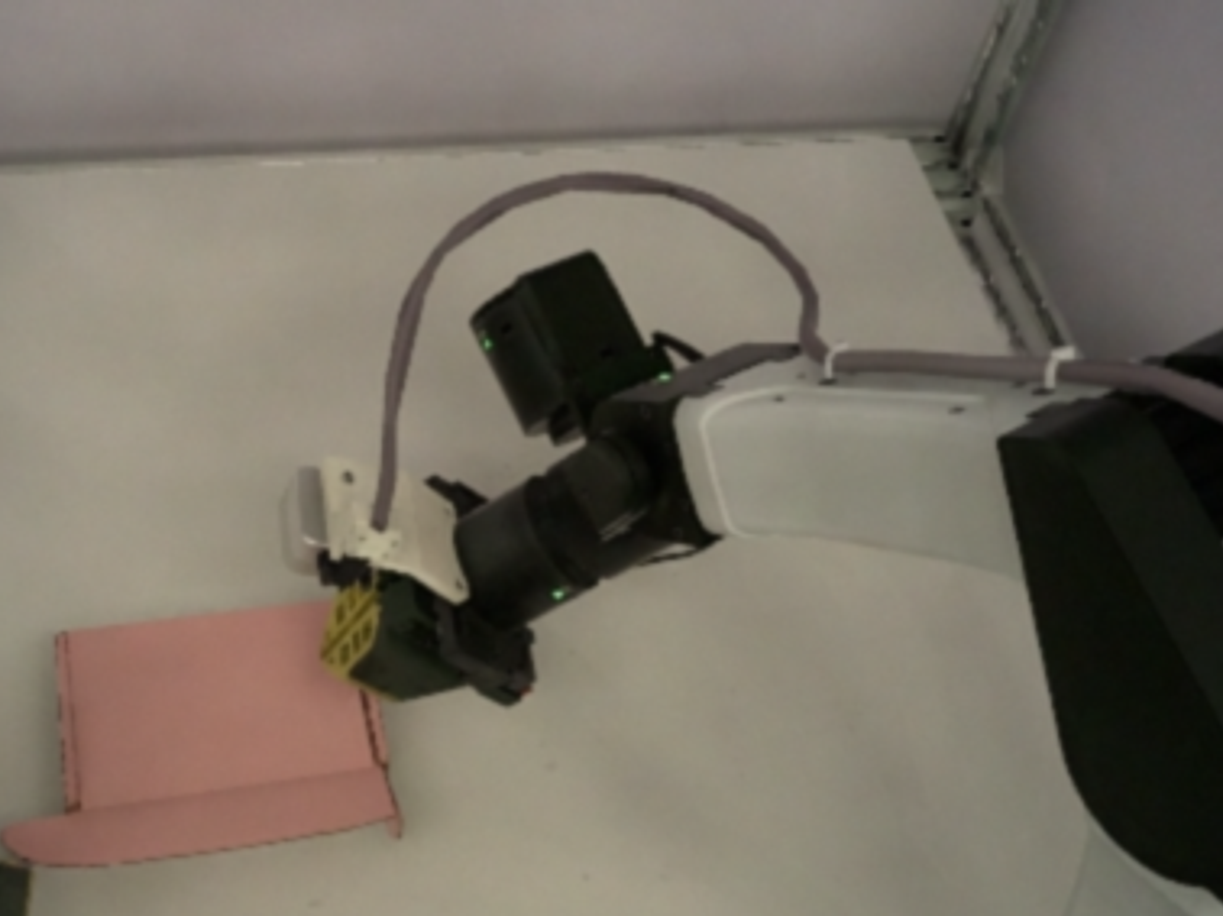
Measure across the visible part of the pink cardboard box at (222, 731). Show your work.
Physical size ≈ 15.4 cm
Edges: (61, 746), (381, 718)
Apparent size = √((381 - 61)² + (746 - 718)²) = 321 px
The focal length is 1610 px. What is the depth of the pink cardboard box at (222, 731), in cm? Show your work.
Depth = focal length · physical size / apparent size = 1610 · 15.4 / 321 = 77.2 cm
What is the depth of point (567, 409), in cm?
68.5
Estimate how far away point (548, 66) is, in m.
1.107
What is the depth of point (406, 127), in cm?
112.8
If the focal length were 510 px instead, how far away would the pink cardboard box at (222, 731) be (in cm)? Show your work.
Depth = focal length · physical size / apparent size = 510 · 15.4 / 321 = 24.5 cm
